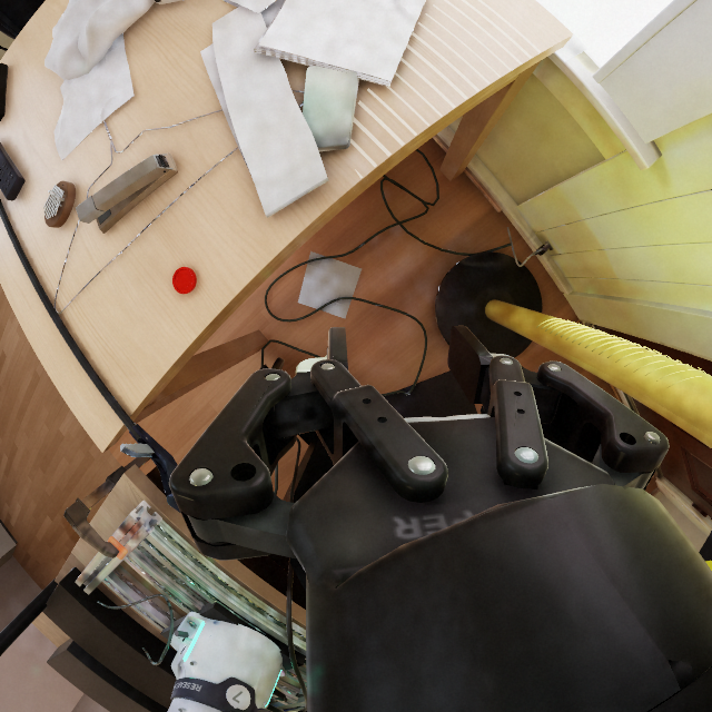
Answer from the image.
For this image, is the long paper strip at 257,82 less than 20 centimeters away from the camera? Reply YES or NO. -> NO
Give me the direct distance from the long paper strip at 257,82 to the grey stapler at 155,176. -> about 15.9 centimeters
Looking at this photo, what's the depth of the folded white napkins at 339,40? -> about 29.9 centimeters
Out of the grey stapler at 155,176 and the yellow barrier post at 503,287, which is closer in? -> the grey stapler
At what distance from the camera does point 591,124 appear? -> about 39.2 centimeters
